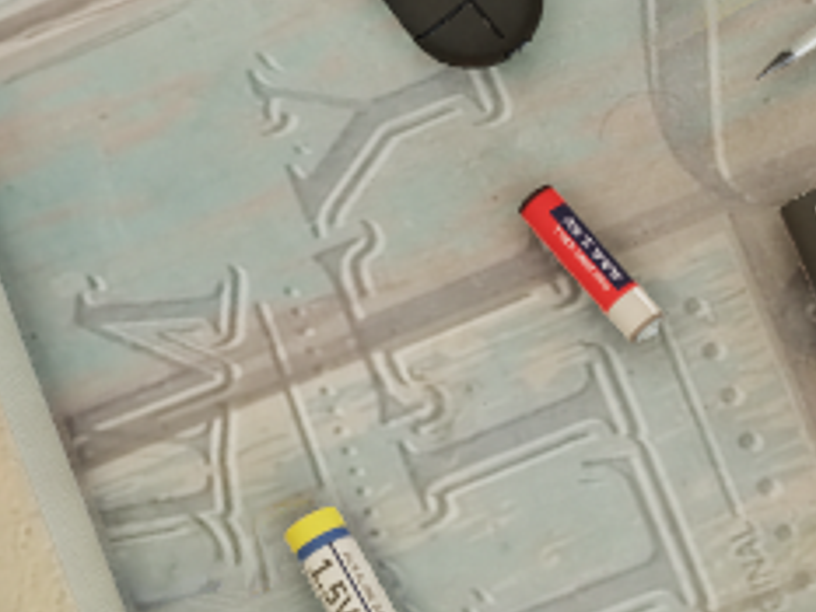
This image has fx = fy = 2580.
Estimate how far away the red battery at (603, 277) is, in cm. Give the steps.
Physical span: about 4.5 cm
Endpoints: (529, 193), (653, 335)
Span in the image = sqrt((653 - 529)^2 + (335 - 193)^2) = 189 px
Depth = focal length * physical span / span in the image = 2580 * 4.5 / 189 = 61.4 cm
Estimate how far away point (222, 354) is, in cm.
62.6
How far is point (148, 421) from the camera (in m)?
0.626
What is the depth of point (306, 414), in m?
0.620
